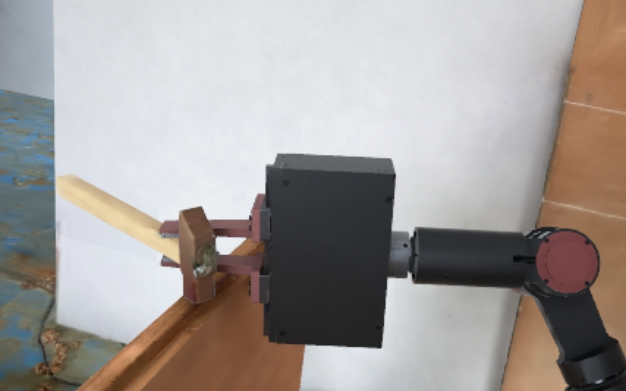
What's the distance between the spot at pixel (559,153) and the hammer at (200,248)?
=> 691mm
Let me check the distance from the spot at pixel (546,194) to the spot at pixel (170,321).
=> 702mm
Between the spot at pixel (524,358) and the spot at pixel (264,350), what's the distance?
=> 541mm
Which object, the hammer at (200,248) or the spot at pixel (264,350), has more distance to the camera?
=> the spot at pixel (264,350)
